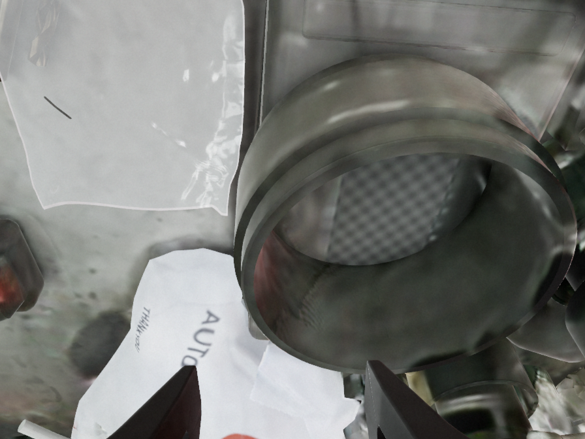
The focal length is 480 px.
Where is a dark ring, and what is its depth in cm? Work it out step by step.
Pixel: (371, 100)
Edge pixels: (234, 265), (554, 160)
Span in the image = sqrt((554 - 234)^2 + (265 - 160)^2) = 337 px
Real span: about 10.9 cm
Distance = focal length * real span / span in the image = 480 * 10.9 / 337 = 15.5 cm
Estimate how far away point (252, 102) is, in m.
0.245
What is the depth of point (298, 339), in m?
0.197
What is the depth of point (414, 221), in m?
0.235
